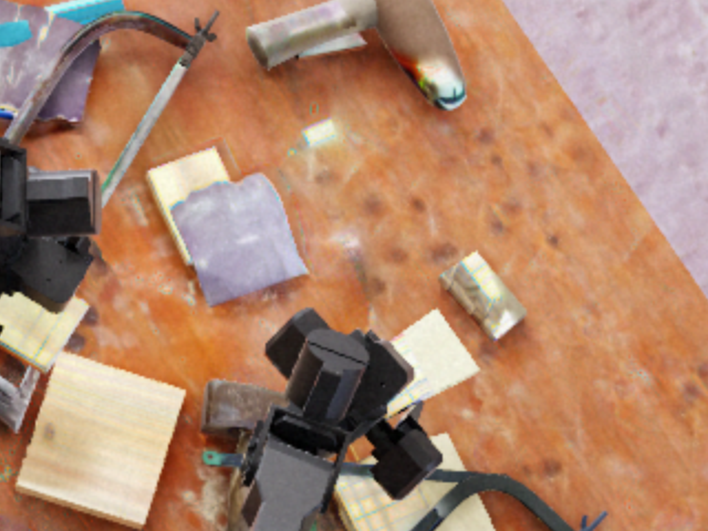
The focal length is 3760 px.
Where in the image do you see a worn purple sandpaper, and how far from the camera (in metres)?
(14, 71), 3.540 metres

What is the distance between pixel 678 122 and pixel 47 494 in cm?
144.5

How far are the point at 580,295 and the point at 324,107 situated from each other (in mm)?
304

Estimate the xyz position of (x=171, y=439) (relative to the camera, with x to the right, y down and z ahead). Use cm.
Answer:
(-16.8, 16.0, 345.9)

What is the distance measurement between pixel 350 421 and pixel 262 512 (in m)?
0.171

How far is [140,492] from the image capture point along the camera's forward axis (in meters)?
3.416

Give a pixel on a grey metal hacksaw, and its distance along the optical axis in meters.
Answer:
(149, 21), 3.565 meters

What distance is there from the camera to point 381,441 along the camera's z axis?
3.363 m

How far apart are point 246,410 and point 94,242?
22.2cm

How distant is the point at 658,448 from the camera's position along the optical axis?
355.5cm

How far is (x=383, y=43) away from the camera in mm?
3634

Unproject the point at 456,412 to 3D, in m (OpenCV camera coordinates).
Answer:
(0.096, 0.138, 3.525)

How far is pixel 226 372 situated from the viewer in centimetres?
349.1

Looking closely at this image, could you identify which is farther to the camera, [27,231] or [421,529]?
[421,529]

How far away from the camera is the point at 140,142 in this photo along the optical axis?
11.576 ft

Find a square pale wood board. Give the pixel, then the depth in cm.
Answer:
[107, 467], 341.7 cm

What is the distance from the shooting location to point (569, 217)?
361.4 cm

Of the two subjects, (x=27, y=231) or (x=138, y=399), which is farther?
(x=138, y=399)

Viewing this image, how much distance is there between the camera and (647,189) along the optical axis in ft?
15.023
